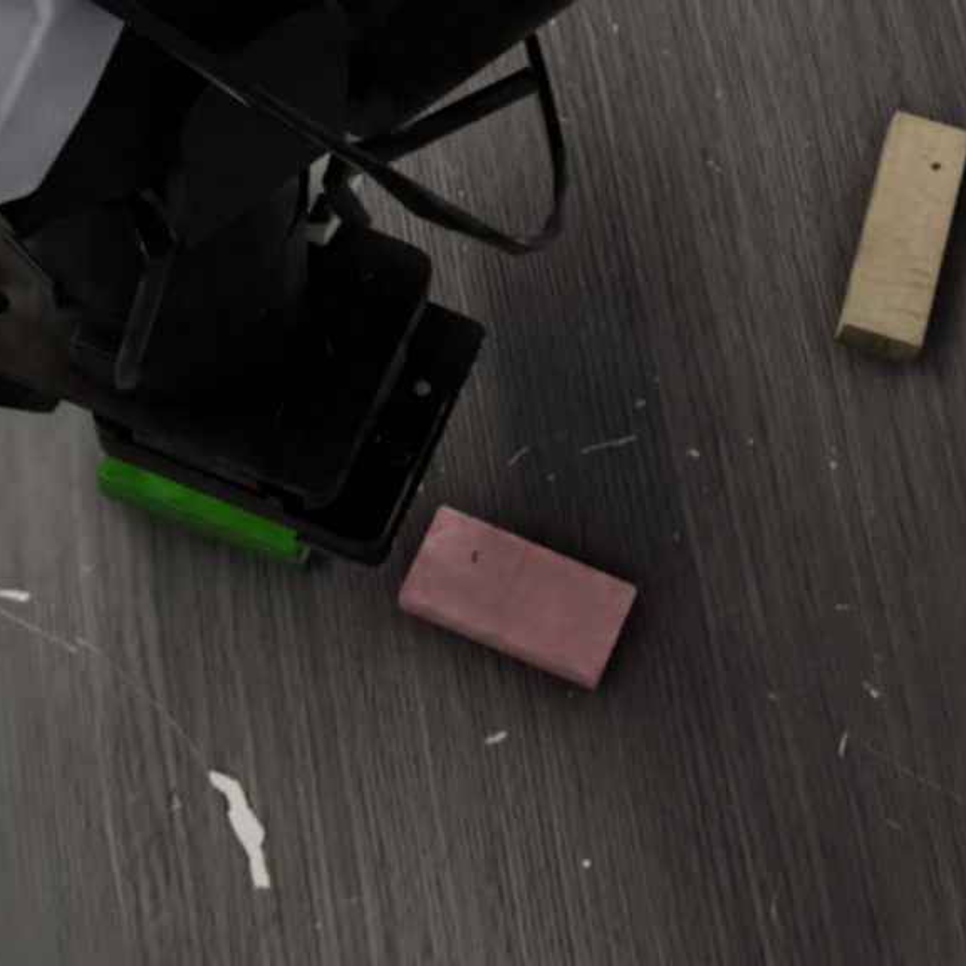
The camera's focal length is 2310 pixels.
### Okay, and how long is the pink block at (540, 618) in millimeters?
59

### Any idea how wide the natural wood block at (928, 210) is in millimeters?
26

### How wide should I open the fingers to get around the pink block at (540, 618) in millimeters?
31

### Can you estimate how far the pink block at (540, 618) is from the natural wood block at (928, 210) in millimeters?
176

